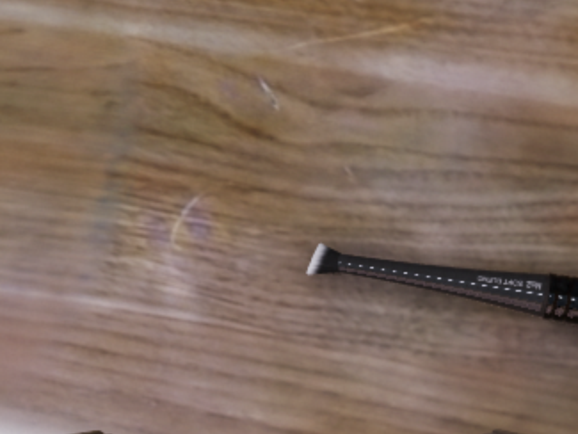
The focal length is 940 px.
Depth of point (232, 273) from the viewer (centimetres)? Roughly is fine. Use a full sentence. The camera sees point (232, 273) at a depth of 35 centimetres.
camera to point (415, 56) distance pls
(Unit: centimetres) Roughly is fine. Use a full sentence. The distance from the camera to point (415, 56) is 37 centimetres.
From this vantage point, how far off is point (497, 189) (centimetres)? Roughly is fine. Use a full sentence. In camera coordinates, point (497, 189) has a depth of 35 centimetres.
